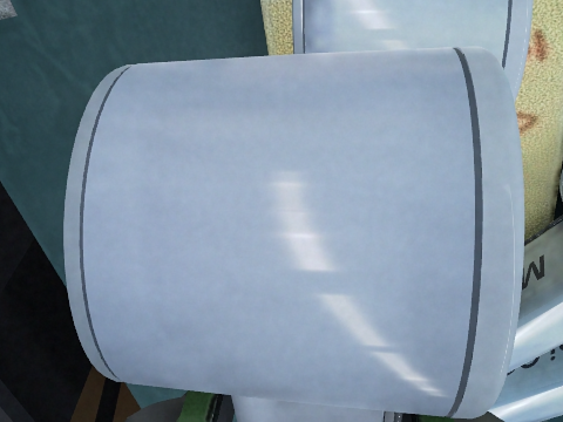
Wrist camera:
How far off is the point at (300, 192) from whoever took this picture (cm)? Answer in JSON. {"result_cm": 7.5}
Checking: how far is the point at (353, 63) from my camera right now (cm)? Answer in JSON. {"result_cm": 8.6}
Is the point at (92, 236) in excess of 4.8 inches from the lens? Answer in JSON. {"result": false}
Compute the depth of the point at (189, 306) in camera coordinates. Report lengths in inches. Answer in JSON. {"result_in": 3.1}
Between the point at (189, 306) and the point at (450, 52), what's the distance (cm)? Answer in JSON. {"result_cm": 5.2}
